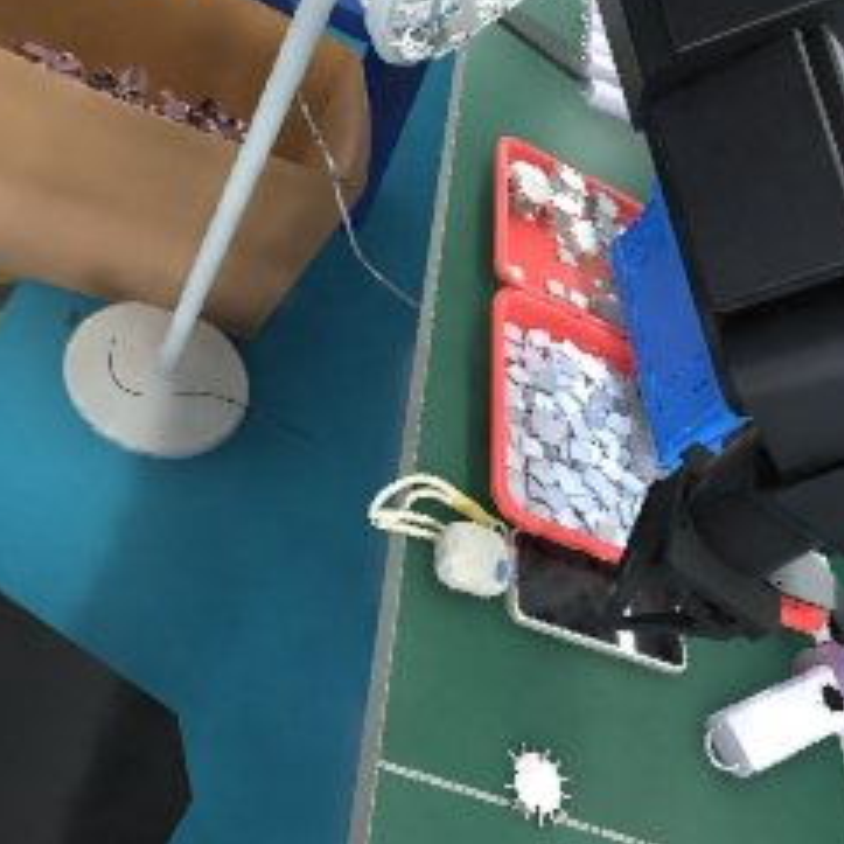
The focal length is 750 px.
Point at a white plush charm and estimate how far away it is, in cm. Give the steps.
Position in the image: (467, 565)
Edges: (388, 484), (507, 580)
Apparent size = sqrt((507 - 388)^2 + (580 - 484)^2) = 153 px
Actual size: about 10.1 cm
Distance = focal length * actual size / apparent size = 750 * 10.1 / 153 = 49.5 cm
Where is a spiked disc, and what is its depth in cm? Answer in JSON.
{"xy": [537, 775], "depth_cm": 46.0}
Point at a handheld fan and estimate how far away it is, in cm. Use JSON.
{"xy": [758, 730], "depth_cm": 52.2}
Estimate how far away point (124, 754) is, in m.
0.784
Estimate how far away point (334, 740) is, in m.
1.132
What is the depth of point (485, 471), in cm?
58.3
